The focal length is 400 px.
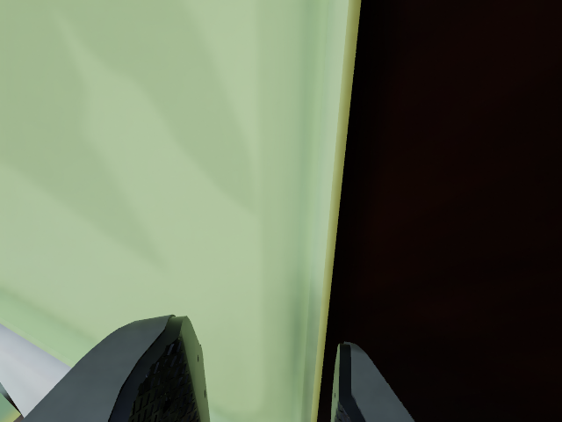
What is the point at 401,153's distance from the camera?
0.091 meters

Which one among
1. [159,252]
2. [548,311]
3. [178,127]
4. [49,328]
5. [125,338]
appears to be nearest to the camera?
[125,338]

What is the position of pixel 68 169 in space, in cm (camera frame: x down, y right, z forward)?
(-1.6, -8.0, 15.2)

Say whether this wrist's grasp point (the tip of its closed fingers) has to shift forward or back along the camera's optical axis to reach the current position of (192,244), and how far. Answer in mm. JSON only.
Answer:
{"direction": "forward", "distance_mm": 38}

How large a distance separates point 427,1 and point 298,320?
91 millimetres

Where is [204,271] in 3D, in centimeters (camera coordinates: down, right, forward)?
(2.1, -2.7, 14.1)

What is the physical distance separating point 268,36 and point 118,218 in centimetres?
9.5

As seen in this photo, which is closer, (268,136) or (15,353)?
(268,136)

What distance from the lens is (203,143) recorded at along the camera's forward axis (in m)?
0.113

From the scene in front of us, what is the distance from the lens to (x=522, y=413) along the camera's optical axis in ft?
0.369

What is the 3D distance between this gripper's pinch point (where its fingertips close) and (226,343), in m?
0.063

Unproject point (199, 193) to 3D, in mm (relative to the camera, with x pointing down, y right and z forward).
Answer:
(-5, -25, 124)

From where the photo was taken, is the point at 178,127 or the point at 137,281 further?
the point at 137,281

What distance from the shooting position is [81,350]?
0.220 metres

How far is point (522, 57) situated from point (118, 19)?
9.5 centimetres

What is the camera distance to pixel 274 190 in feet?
0.357

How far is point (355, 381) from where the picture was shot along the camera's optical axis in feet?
0.262

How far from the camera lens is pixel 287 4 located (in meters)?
0.083

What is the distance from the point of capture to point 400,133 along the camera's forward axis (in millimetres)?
89

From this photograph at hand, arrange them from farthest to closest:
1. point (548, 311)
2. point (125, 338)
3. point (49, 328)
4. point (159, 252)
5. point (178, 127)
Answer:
1. point (49, 328)
2. point (159, 252)
3. point (178, 127)
4. point (548, 311)
5. point (125, 338)

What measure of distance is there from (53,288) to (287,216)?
16.5 cm

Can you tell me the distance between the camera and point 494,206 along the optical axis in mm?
87

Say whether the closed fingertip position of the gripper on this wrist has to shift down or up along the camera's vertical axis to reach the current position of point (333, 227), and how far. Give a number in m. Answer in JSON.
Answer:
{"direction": "up", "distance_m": 0.029}

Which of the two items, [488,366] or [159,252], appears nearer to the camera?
[488,366]

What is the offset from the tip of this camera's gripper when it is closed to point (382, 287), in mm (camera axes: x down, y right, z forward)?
(-12, 31, 14)

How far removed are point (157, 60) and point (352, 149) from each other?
56mm

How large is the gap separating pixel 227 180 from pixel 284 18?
47mm
